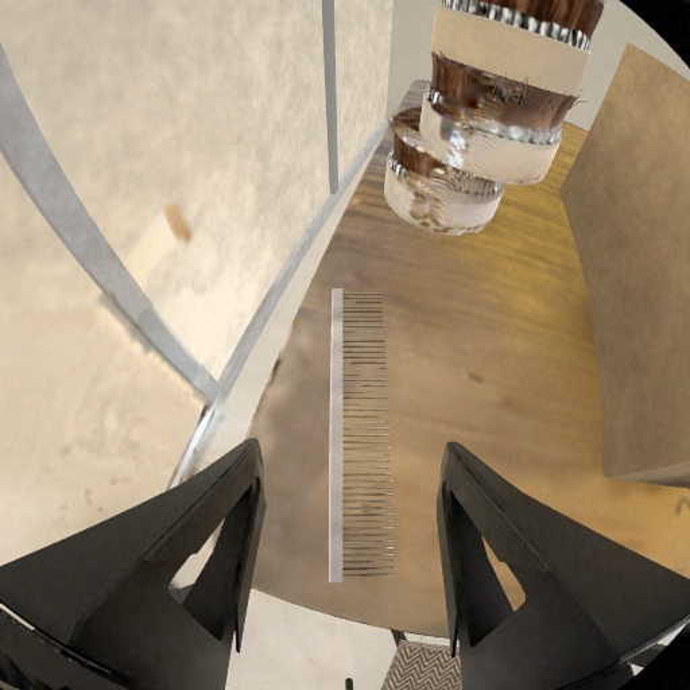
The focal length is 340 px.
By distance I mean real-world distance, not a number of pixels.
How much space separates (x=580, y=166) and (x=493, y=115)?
15.9cm

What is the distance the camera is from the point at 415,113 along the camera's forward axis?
0.193 meters

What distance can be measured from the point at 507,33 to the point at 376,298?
15.7 centimetres

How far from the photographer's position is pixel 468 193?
0.189 metres

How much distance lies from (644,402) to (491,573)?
12.7cm

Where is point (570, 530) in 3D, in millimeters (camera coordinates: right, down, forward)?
(40, 33, 44)

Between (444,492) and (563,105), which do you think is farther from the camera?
(563,105)

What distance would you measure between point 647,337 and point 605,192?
121 mm

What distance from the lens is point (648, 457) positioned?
108 millimetres

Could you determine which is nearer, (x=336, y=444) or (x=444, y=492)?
(x=444, y=492)

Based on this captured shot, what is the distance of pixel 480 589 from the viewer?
0.067 m

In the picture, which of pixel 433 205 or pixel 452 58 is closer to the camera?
pixel 452 58

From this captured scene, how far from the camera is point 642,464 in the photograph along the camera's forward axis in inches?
4.39

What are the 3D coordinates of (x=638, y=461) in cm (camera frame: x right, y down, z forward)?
(14.4, 5.7, 11.5)

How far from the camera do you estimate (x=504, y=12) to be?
0.272 ft

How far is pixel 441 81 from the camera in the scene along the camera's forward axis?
0.136 m

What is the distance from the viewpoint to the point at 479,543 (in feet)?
0.251
